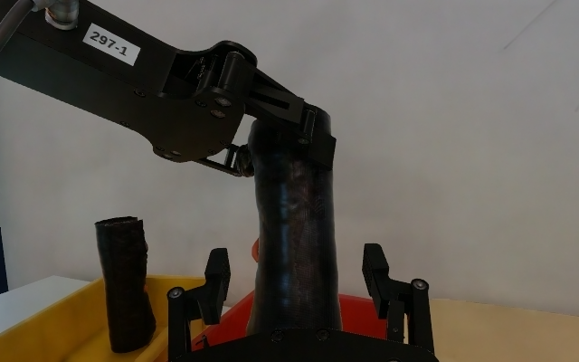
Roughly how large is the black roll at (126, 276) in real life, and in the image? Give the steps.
True size ≈ 16.7 cm
Endpoints: (118, 217), (136, 350)
Apparent size = √((136 − 118)² + (350 − 217)²) = 134 px
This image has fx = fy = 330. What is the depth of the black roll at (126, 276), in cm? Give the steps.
Depth = focal length × true size ÷ apparent size = 330 × 16.7 ÷ 134 = 41.1 cm
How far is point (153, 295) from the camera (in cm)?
47.4
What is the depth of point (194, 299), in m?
0.14
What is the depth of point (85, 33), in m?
0.12
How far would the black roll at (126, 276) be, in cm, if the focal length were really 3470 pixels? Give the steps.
Depth = focal length × true size ÷ apparent size = 3470 × 16.7 ÷ 134 = 432.5 cm
